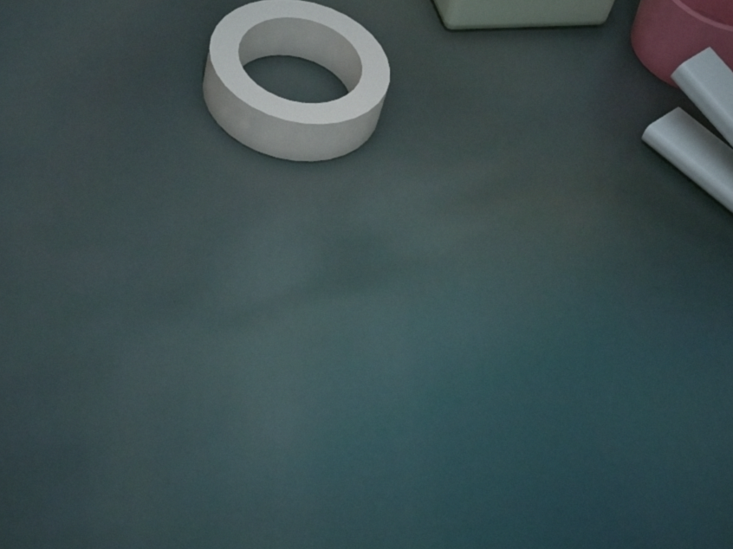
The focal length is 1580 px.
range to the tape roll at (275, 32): 569 mm
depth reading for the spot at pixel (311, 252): 520 mm
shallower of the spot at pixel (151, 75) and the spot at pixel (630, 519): the spot at pixel (630, 519)
